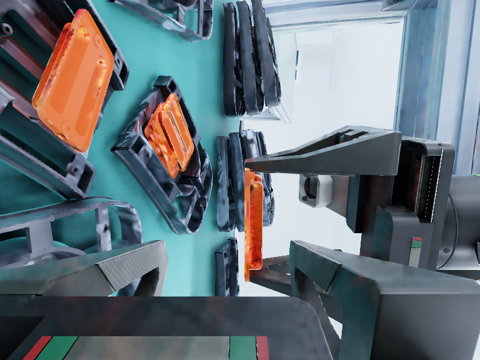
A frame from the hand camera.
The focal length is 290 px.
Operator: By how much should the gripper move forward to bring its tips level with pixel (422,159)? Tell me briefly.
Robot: Approx. 2.2 cm.
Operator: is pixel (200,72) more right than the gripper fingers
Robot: no
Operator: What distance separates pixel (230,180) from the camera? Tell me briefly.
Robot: Estimated at 45.7 cm.
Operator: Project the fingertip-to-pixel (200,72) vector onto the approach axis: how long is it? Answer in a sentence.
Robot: It's 28.2 cm.
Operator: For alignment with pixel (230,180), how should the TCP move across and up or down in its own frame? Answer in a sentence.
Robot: Go 1.0 cm left and 5.6 cm down.
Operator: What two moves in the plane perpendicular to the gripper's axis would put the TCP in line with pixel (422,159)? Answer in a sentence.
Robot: You'd move 9.5 cm right and 3.9 cm up.
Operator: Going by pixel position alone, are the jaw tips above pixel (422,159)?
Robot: No.
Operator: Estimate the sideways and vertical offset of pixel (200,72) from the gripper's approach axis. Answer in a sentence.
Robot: Go 4.6 cm left and 10.2 cm up.
